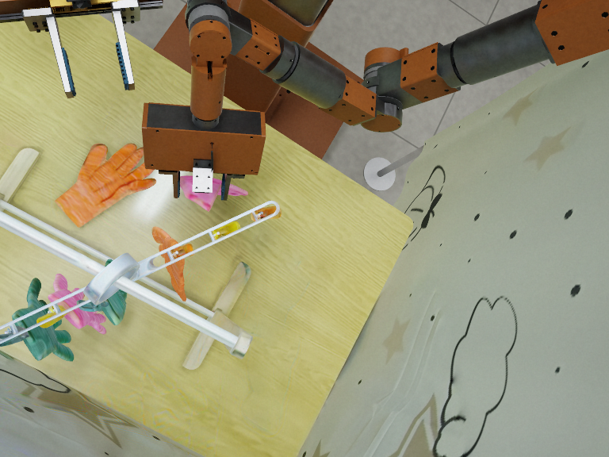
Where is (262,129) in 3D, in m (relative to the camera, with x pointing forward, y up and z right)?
(0.739, 0.131, -0.056)

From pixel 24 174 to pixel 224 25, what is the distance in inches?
21.96

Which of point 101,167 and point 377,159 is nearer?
point 101,167

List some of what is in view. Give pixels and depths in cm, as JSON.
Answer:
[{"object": "orange glove", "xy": [105, 189], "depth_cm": 100.7}, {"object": "clothes rack", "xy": [7, 185], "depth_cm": 96.9}, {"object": "white plastic hanger", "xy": [120, 269], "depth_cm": 57.6}]

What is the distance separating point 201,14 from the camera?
2.001ft

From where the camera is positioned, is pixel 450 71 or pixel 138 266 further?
pixel 450 71

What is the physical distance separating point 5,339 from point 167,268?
0.771ft

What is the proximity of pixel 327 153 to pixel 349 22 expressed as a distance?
501 mm

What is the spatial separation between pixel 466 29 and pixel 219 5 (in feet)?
5.798

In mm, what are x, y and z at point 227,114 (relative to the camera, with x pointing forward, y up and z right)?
(740, 151, -103)

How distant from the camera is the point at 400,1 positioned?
6.841 feet

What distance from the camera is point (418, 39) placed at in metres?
2.085

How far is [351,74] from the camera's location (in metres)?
1.693

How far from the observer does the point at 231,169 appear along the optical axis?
2.592ft

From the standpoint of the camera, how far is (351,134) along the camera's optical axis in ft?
6.455

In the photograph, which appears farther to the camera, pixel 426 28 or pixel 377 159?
pixel 426 28

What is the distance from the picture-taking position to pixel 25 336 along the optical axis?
2.362 feet

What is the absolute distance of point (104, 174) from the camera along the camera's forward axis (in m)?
1.009
